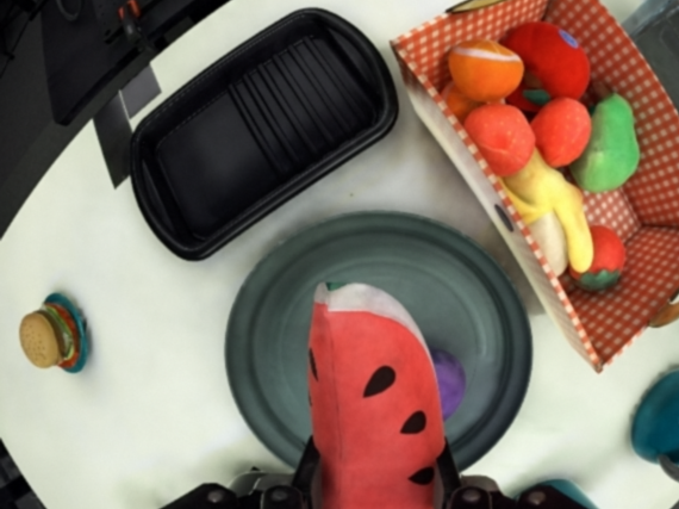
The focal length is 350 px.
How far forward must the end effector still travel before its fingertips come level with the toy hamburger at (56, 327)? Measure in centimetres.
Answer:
13.1
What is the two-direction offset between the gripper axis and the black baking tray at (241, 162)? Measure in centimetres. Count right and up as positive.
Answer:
(-12.5, 15.8)
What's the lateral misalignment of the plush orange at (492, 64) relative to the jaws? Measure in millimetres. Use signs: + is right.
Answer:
75
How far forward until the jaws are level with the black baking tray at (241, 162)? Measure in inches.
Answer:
6.5
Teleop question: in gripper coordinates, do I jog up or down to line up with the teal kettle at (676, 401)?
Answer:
down
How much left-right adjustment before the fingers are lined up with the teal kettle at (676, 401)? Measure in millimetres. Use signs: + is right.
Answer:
309
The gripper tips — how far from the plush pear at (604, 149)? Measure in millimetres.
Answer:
256
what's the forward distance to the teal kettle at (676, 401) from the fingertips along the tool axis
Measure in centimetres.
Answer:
12.6
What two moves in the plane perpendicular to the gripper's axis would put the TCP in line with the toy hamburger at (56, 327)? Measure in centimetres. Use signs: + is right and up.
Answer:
(-34.9, -1.6)
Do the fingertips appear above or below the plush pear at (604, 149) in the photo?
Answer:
below
